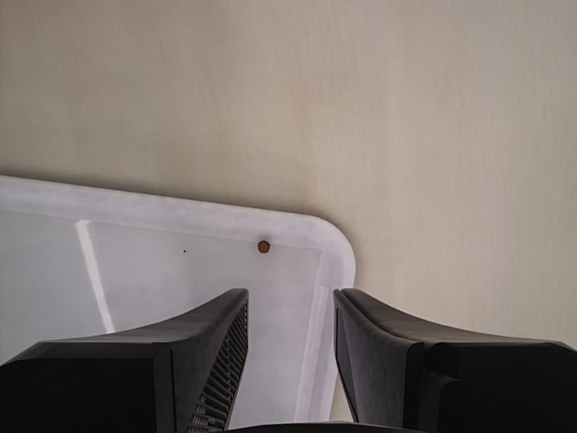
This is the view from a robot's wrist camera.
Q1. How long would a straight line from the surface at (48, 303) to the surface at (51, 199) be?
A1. approx. 66 millimetres

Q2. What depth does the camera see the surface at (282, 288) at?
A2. approx. 174 millimetres

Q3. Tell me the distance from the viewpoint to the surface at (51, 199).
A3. approx. 158 millimetres

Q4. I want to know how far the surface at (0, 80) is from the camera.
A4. approx. 157 millimetres

